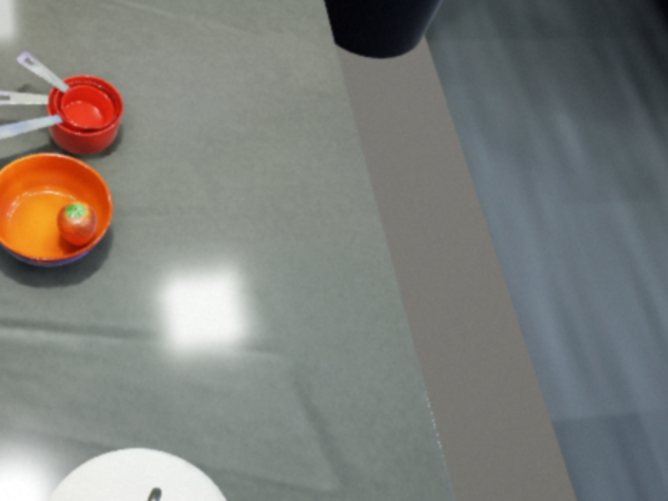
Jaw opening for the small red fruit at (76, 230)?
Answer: 0.04 m
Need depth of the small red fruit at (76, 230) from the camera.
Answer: 1.24 m
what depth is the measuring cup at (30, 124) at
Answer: 1.30 m
